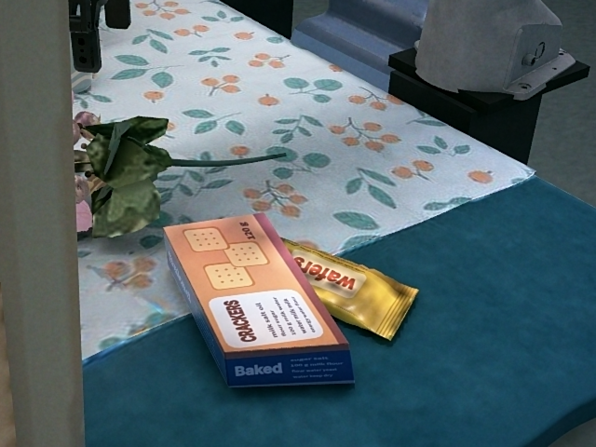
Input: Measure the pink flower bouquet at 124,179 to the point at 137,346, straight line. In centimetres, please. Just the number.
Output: 17.1
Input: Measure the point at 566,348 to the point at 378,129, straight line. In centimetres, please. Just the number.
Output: 39.6
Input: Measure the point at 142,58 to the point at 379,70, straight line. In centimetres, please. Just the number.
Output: 36.3
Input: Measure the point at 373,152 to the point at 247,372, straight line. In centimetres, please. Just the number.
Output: 40.7
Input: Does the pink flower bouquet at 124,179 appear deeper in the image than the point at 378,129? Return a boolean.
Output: false
